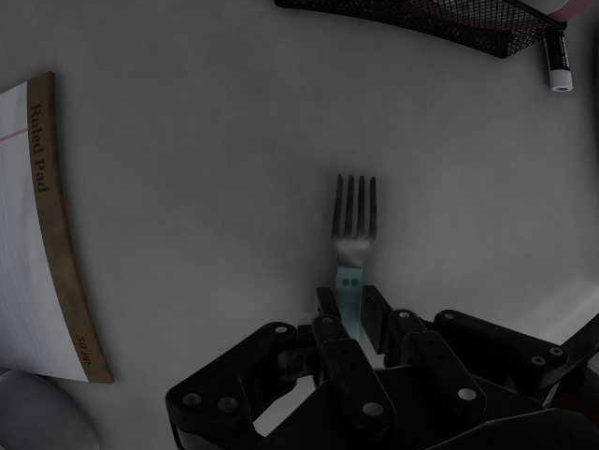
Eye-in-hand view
> Move the jaws to point at the white notepad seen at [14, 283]: how far each way?
(A) left by 22.9 cm, then down by 0.5 cm (B) right by 22.9 cm, then down by 0.5 cm
(A)
> find the forward offset of the white notepad from the fingertips along the tool axis
0.8 cm
